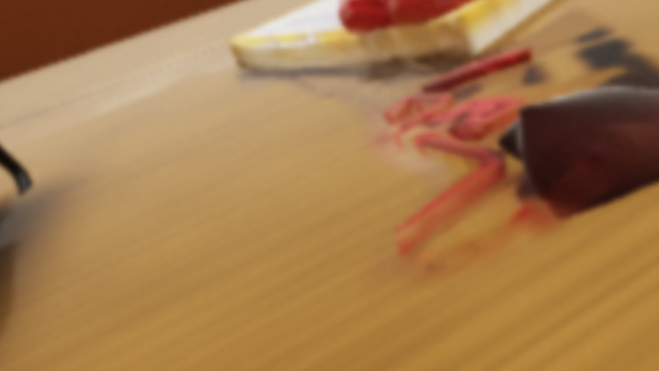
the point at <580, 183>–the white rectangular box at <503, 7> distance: 0.354 meters
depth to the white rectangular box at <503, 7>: 0.590 meters
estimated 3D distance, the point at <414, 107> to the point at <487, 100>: 0.077 meters
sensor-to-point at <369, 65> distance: 0.665 meters
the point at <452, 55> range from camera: 0.563 meters
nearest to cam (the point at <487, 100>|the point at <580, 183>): the point at <580, 183>
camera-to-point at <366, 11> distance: 0.601 meters
